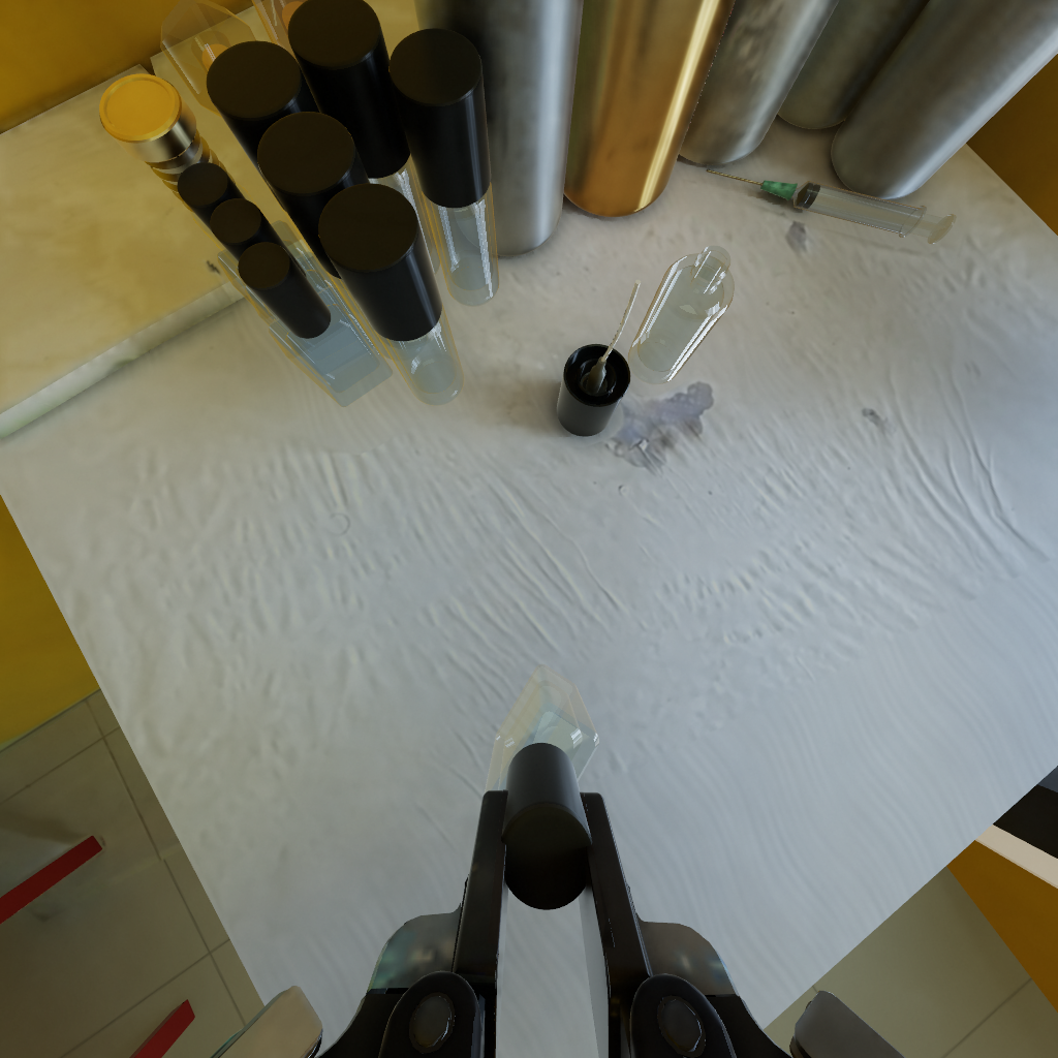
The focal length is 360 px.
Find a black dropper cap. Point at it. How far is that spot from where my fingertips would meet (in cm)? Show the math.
Where the fingertips would meet: at (542, 827), depth ≈ 8.8 cm
Black dropper cap: at (580, 406), depth ≈ 17.1 cm
Ahead = object depth − fingertip depth = 17.1 − 8.8 = 8.3 cm
Right of the fingertips ≈ 2.1 cm
Down from the fingertips ≈ -13.3 cm
Straight-line distance = √(ahead² + right² + down²) = √(8.3² + 2.1² + (-13.3)²) = 15.8 cm
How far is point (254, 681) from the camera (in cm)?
18.5
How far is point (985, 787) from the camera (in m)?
0.184
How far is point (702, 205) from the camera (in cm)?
22.5
